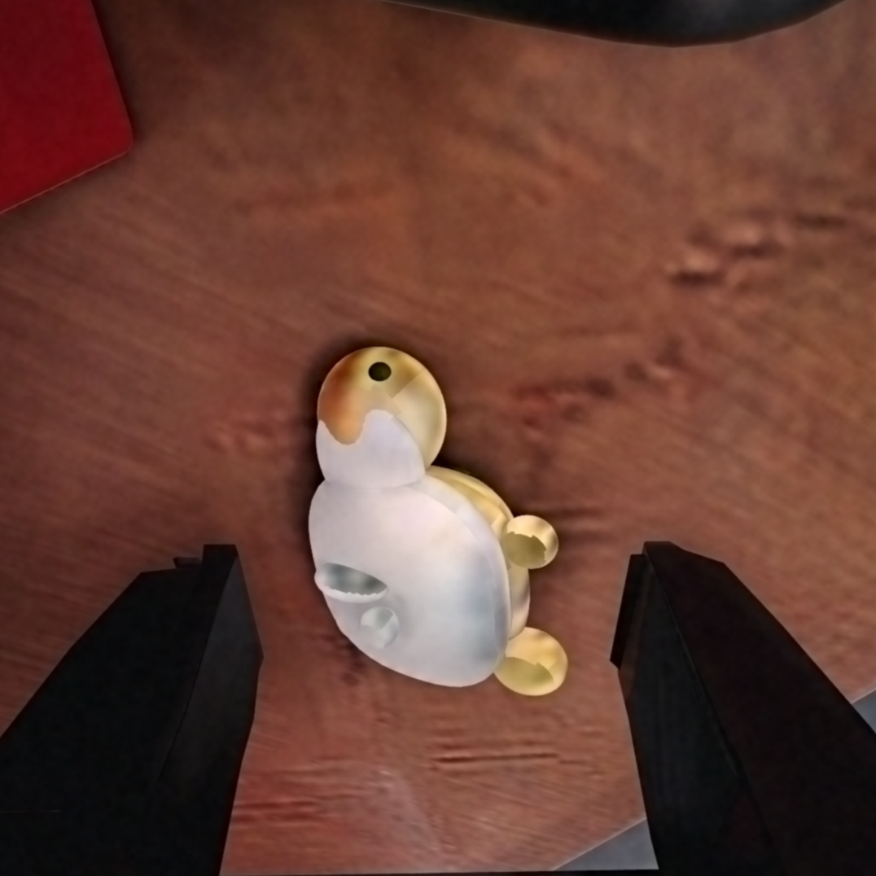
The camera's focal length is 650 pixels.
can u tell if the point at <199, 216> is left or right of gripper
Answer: Left.
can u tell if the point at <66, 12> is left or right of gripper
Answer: Left.
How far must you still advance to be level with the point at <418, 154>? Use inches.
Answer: 0.6 inches.
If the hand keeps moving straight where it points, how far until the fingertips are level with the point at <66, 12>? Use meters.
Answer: 0.009 meters.
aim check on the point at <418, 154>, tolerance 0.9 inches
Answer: No.
